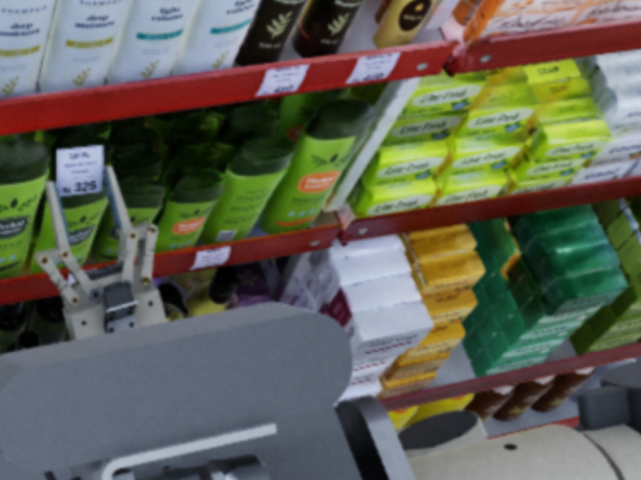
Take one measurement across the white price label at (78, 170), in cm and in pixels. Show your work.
Real size ≈ 4.0 cm
Edges: (56, 170), (102, 170)
Apparent size = 102 - 56 = 46 px
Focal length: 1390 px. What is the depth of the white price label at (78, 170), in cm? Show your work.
Depth = focal length × real size / apparent size = 1390 × 4.0 / 46 = 120.9 cm
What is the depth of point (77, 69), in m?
1.129
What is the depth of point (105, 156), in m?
1.327
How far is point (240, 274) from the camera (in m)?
1.691
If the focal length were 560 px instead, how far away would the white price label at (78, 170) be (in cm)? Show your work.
Depth = focal length × real size / apparent size = 560 × 4.0 / 46 = 48.7 cm
